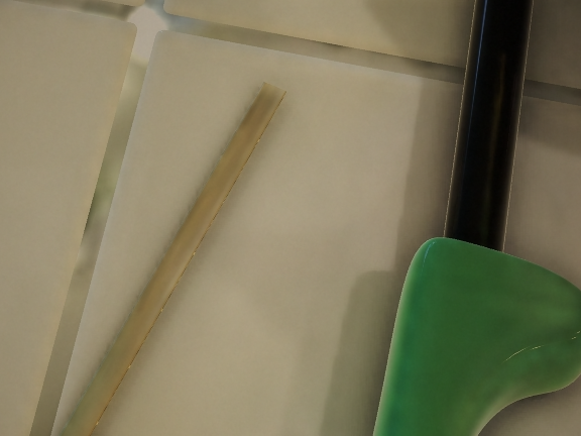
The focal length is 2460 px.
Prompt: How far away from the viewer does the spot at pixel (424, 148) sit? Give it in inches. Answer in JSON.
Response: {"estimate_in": 19.3}

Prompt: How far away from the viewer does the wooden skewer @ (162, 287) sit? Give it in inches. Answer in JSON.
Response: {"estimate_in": 18.6}

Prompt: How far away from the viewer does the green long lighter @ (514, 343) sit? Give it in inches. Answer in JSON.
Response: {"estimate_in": 17.5}

